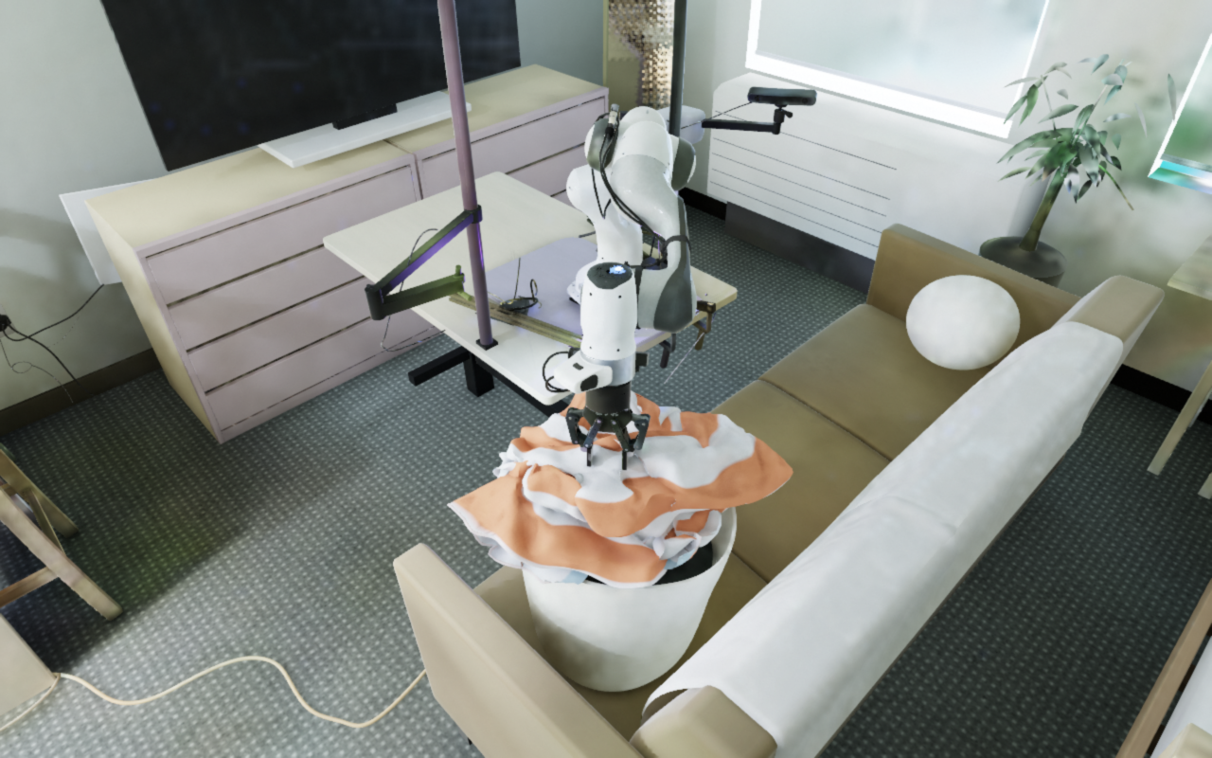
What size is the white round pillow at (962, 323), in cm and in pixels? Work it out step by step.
Real size ≈ 27.5 cm
Opposite edges: (962, 274), (962, 369)
Size in pixels = 369 - 274 = 95 px
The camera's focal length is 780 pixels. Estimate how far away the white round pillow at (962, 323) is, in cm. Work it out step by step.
Depth = focal length × real size / size in pixels = 780 × 27.5 / 95 = 225.8 cm
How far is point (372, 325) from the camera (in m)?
3.02
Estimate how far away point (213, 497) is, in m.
2.58
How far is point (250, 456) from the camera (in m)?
2.73
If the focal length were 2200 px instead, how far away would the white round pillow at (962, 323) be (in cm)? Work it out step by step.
Depth = focal length × real size / size in pixels = 2200 × 27.5 / 95 = 636.8 cm
